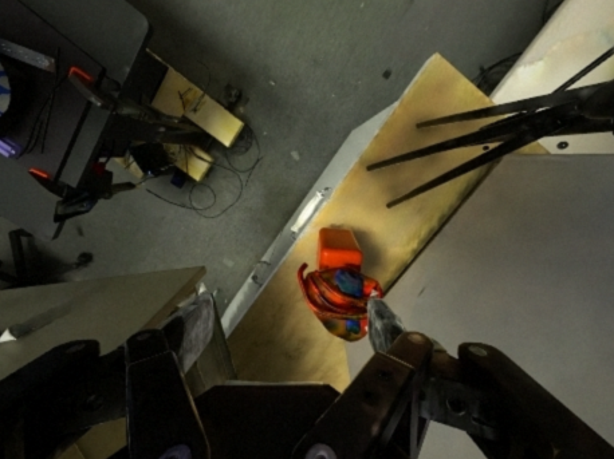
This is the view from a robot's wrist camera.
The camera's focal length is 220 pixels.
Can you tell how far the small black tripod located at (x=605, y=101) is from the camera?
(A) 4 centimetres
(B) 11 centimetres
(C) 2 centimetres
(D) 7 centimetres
(B) 11 centimetres
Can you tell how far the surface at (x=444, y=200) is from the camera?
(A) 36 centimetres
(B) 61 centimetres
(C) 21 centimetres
(A) 36 centimetres
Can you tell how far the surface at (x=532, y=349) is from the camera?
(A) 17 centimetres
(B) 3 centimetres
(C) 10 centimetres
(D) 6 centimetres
(A) 17 centimetres
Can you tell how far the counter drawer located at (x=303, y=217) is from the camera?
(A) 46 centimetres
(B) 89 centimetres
(A) 46 centimetres
